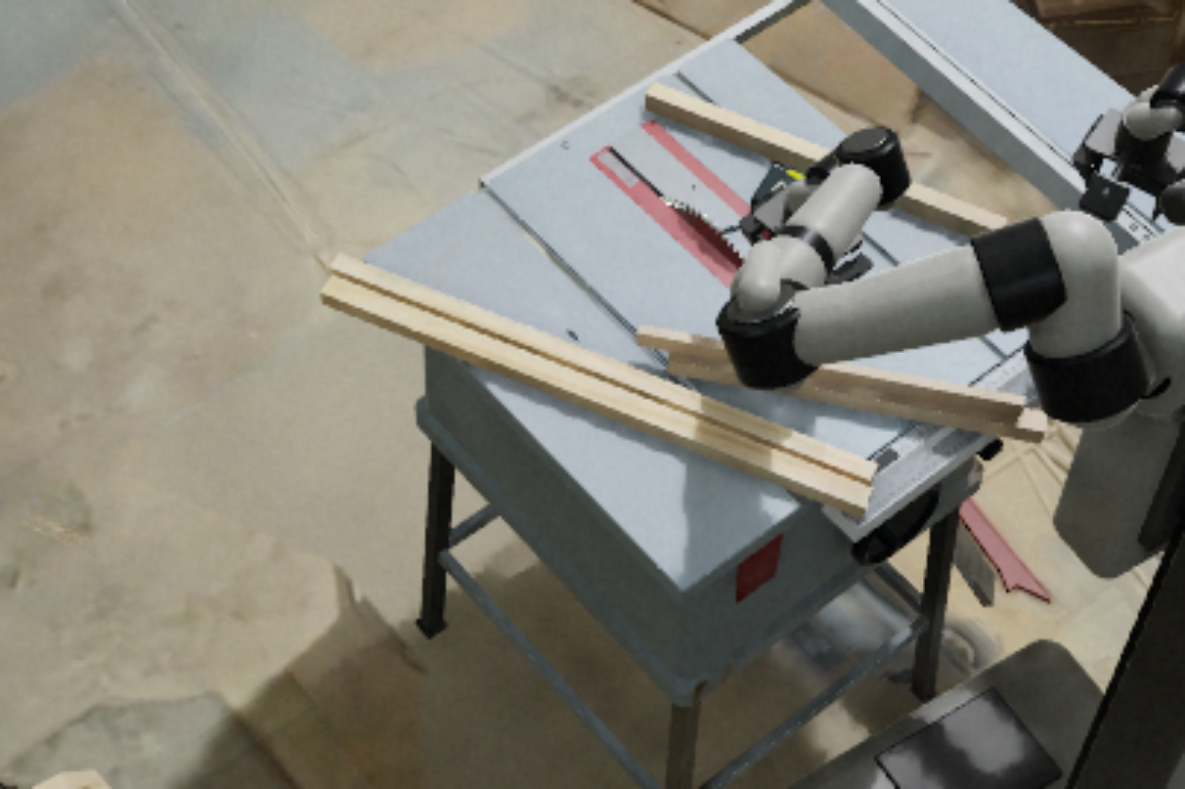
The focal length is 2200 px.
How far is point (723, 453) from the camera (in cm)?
233.0
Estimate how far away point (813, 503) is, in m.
2.334
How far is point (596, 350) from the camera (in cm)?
243.8
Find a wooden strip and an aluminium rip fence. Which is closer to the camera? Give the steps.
Wooden strip: pixel (852, 461), depth ≈ 231.8 cm
Aluminium rip fence: pixel (916, 54), depth ≈ 265.2 cm
Comparison: 231.8 < 265.2
Closer to the camera: wooden strip
